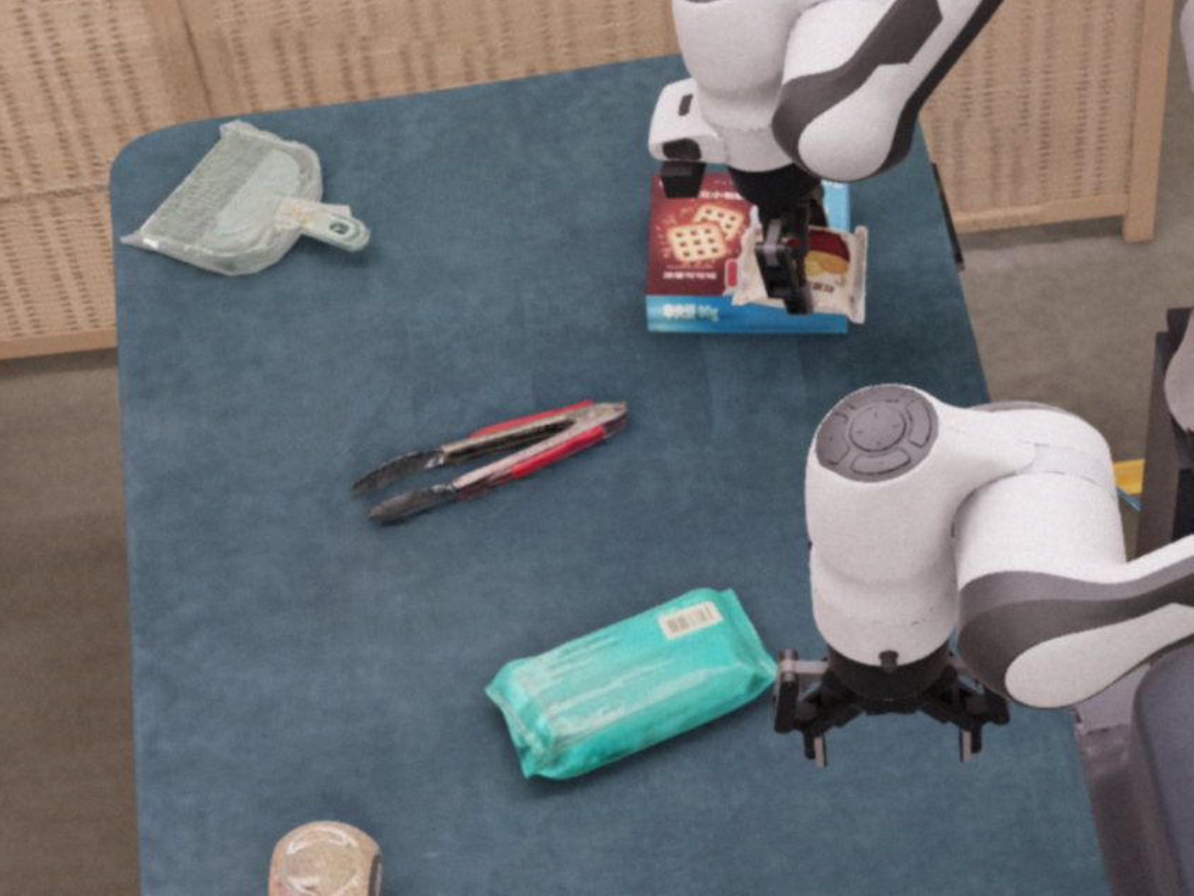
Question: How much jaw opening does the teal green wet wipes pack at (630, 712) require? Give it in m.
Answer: 0.10

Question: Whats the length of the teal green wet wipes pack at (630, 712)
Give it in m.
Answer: 0.20

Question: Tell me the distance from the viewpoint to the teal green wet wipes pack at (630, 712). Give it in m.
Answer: 2.45

